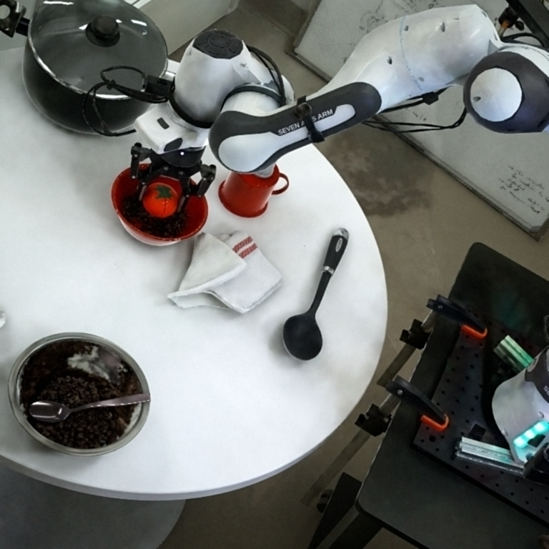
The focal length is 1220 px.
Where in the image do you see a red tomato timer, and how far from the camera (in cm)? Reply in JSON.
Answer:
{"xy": [161, 201], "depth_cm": 197.7}

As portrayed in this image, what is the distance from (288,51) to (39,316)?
1.866 meters

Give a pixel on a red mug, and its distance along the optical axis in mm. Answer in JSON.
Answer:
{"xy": [238, 189], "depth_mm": 2082}

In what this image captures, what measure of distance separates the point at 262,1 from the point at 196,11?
33.2cm

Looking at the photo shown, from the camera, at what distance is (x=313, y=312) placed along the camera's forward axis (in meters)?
2.010

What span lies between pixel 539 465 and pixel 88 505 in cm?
123.8

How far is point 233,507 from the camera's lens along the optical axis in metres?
2.612

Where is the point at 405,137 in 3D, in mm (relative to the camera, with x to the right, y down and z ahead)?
(374, -391, 3486)

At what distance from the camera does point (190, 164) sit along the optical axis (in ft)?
6.214

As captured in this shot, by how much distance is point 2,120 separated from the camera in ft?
6.802

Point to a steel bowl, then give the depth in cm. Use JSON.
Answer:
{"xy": [40, 362], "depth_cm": 176.0}

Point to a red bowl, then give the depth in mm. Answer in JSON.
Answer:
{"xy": [125, 186], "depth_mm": 2034}

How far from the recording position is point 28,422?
1665mm

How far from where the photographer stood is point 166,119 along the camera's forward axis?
5.995 feet

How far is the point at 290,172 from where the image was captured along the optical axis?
2.223 metres

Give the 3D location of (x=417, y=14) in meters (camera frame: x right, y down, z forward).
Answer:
(0.194, -0.353, 1.658)

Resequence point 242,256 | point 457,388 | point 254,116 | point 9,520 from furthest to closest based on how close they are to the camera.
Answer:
1. point 9,520
2. point 242,256
3. point 457,388
4. point 254,116

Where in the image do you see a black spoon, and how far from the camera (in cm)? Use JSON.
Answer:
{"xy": [309, 346], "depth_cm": 198.7}

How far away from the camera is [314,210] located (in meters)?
2.186

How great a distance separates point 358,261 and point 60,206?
0.526m

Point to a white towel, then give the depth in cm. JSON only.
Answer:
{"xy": [222, 266], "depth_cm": 196.1}

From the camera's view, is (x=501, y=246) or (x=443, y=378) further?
(x=501, y=246)
